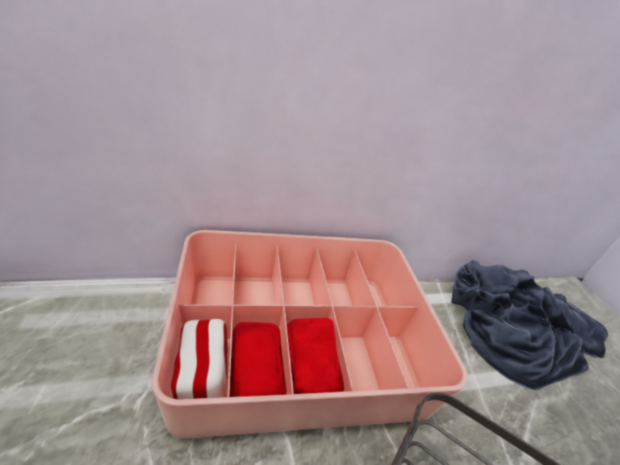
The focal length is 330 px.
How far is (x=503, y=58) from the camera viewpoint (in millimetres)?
380

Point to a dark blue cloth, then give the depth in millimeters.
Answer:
[510,305], 488 millimeters

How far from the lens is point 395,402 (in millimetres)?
328

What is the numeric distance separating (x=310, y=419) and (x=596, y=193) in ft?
1.88

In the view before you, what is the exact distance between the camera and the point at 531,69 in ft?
1.30

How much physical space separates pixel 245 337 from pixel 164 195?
199 millimetres

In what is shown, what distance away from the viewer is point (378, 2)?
32.2cm

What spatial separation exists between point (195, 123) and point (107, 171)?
116mm

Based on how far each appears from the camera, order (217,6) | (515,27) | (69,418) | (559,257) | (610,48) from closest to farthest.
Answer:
1. (217,6)
2. (69,418)
3. (515,27)
4. (610,48)
5. (559,257)

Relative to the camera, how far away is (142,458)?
1.007 ft

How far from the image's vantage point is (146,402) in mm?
346

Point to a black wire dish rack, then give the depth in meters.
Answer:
(405,441), 0.247 meters

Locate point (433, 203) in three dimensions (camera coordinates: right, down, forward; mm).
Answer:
(182, -42, 495)

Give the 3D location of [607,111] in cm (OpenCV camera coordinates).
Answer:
(40.2, -16.4, 45.2)

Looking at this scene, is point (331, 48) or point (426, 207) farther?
point (426, 207)

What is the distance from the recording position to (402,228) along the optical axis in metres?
0.52

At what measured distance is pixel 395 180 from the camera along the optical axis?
459 mm

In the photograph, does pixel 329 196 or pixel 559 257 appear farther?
pixel 559 257

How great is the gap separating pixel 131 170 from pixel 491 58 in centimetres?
42.7
